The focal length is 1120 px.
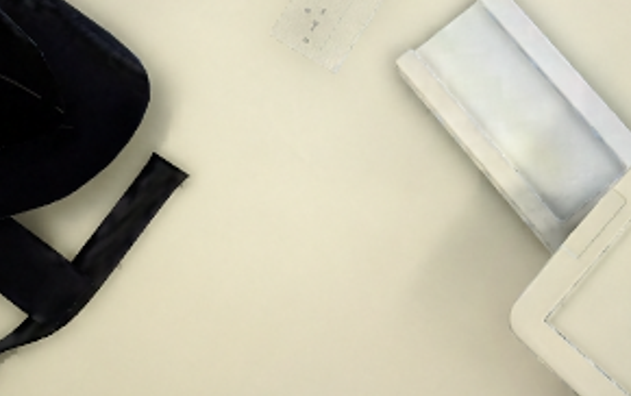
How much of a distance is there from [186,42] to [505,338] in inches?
15.14

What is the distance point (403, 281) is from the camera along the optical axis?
948 millimetres

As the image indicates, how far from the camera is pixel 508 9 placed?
94.6cm

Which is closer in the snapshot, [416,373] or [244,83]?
[416,373]

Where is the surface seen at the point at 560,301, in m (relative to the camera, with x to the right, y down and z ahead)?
(0.178, 0.076, 0.810)

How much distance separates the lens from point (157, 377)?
0.966 m

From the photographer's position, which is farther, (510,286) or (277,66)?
(277,66)

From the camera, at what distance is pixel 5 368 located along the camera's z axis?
987 millimetres

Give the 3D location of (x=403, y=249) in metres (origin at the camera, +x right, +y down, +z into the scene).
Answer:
(0.075, 0.043, 0.953)

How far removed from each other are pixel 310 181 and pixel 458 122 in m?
0.139

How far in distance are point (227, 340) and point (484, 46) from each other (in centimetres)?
33.2

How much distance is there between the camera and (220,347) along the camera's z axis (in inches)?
37.90

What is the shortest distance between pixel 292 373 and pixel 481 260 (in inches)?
7.20

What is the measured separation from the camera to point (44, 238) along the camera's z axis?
100.2cm

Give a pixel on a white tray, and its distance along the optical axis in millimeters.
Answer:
[490, 85], 950 millimeters

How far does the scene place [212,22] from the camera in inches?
39.89

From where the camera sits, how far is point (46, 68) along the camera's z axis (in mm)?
946
